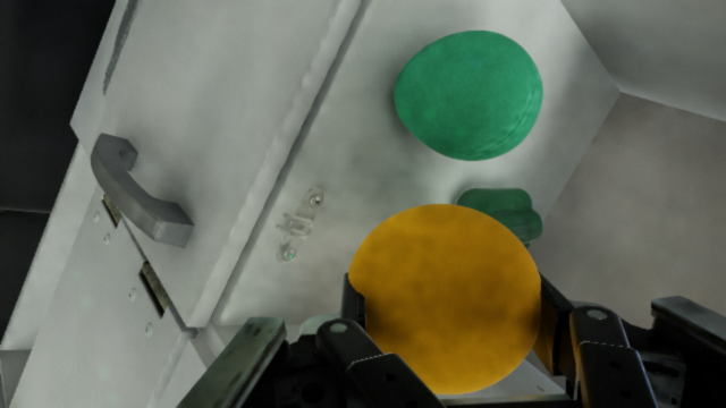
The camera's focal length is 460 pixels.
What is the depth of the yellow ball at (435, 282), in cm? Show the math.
True size ≈ 6.1 cm
Edge pixels: (371, 231), (527, 355)
Size in pixels = √((527 - 371)² + (355 - 231)²) = 199 px
Distance from the camera = focal length · true size / size in pixels = 460 · 6.1 / 199 = 14.1 cm
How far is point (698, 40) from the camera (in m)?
0.24
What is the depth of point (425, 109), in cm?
19.6
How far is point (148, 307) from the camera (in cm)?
24.9
